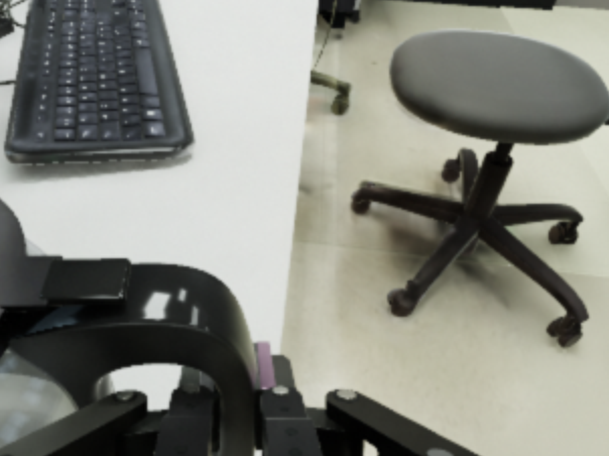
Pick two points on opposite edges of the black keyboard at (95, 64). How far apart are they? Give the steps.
Actual size ≈ 16.0 cm
Endpoints: (18, 67), (175, 62)
Size in the image = √((175 - 18)² + (67 - 62)²) = 157 px
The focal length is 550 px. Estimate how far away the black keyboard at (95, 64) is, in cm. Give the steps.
Depth = focal length × actual size / size in the image = 550 × 16.0 / 157 = 56.1 cm
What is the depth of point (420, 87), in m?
1.073
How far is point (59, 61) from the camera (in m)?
0.565
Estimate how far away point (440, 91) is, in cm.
105.4
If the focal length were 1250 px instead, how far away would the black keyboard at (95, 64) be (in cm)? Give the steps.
Depth = focal length × actual size / size in the image = 1250 × 16.0 / 157 = 127.4 cm
